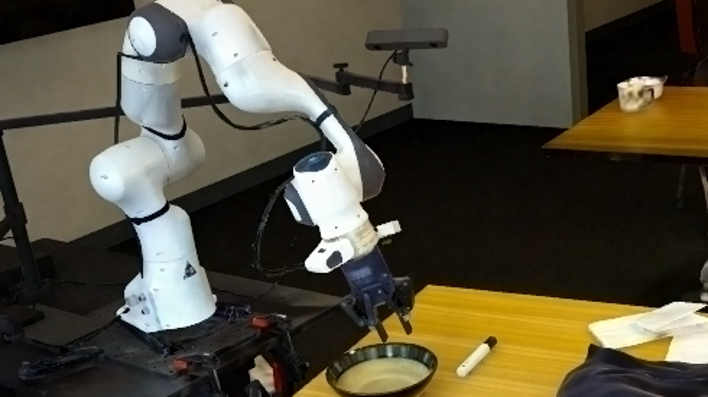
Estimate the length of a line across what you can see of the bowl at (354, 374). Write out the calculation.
True size ≈ 19.9 cm
Opposite edges: (325, 376), (434, 376)
Apparent size = 434 − 325 = 109 px
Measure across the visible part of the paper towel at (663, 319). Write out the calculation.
True size ≈ 12.5 cm
Opposite edges: (634, 324), (698, 315)
Apparent size = √((698 − 634)² + (324 − 315)²) = 65 px
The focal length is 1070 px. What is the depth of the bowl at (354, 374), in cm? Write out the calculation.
Distance from the camera = focal length × true size / apparent size = 1070 × 19.9 / 109 = 195.3 cm
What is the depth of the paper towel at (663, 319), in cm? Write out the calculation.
Distance from the camera = focal length × true size / apparent size = 1070 × 12.5 / 65 = 205.8 cm
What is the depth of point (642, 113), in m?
3.622
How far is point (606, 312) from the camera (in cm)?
219.1
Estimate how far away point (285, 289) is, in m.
2.492
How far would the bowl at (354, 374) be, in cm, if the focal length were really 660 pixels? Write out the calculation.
Distance from the camera = focal length × true size / apparent size = 660 × 19.9 / 109 = 120.5 cm
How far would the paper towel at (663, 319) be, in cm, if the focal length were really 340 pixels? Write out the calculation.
Distance from the camera = focal length × true size / apparent size = 340 × 12.5 / 65 = 65.4 cm
